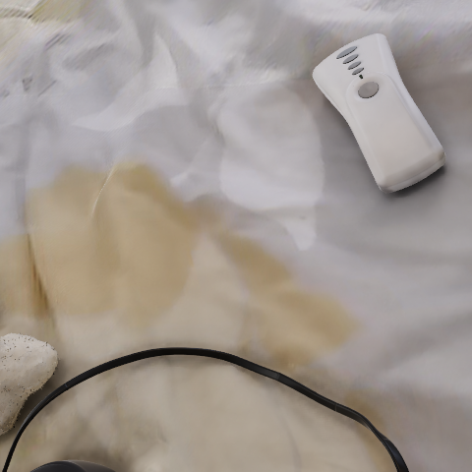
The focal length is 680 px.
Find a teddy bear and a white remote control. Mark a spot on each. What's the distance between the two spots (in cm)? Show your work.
Teddy bear: at (9, 385), depth ≈ 43.8 cm
White remote control: at (382, 135), depth ≈ 44.3 cm
Gap in the image plane ≈ 29.2 cm
Depth gap = 44.3 - 43.8 = 0.5 cm
Straight-line distance = √(gap in the image plane² + depth gap²) = √(29.2² + 0.5²) = 29.2 cm
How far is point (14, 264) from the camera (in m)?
0.549
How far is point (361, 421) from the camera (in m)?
0.344
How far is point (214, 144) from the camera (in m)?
0.545
